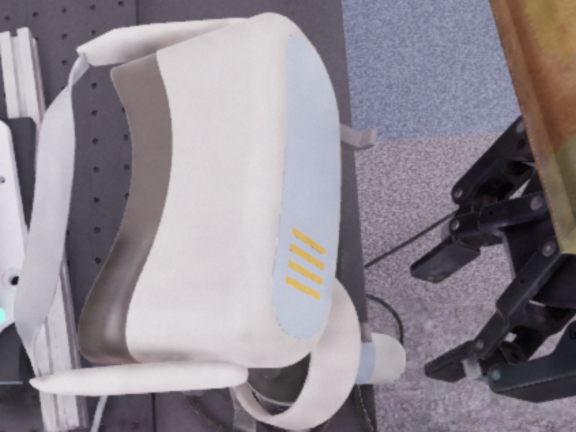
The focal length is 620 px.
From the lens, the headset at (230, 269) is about 24.6 centimetres away.
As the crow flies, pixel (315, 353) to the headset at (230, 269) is 9.2 centimetres.
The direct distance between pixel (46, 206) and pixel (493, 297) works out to 113.4 centimetres.
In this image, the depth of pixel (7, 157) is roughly 45.3 centimetres.
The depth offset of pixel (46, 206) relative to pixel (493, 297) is -97.2 centimetres.
